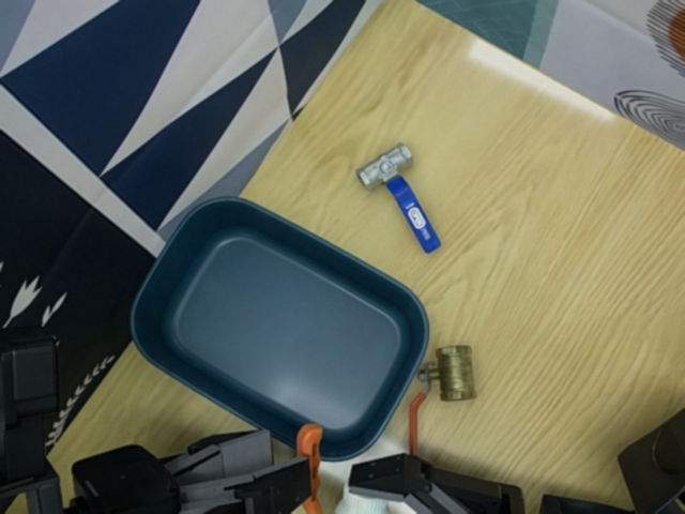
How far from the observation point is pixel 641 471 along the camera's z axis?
1.774 feet

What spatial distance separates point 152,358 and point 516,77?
17.19 inches

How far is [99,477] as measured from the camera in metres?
0.473

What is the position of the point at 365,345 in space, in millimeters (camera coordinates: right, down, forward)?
(21, 81, 739)

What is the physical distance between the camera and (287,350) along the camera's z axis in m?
0.741

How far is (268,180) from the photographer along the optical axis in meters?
0.779

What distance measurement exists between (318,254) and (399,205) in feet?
0.289

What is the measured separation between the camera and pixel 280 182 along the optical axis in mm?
778

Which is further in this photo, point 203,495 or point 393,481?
point 393,481

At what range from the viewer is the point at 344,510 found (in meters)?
0.559

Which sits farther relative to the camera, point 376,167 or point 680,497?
point 376,167

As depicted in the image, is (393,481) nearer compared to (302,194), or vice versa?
(393,481)

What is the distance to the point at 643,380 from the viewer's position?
0.721 metres

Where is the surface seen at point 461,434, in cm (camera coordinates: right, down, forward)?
(10.7, 15.9, 72.0)

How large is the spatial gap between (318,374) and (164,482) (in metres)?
0.285

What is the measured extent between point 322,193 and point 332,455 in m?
0.252

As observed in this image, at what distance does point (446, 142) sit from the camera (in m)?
0.777
